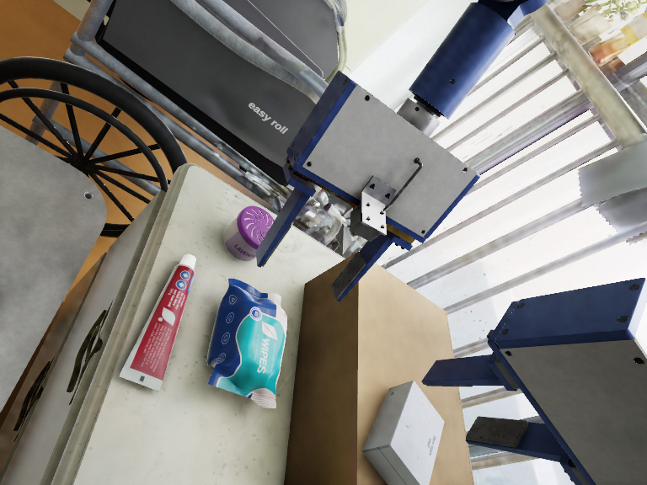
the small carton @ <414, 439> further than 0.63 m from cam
No.
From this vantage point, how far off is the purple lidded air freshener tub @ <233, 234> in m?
0.516 m.
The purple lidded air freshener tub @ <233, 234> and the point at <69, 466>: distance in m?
0.280 m.
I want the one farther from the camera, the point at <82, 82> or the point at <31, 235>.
The point at <82, 82>.
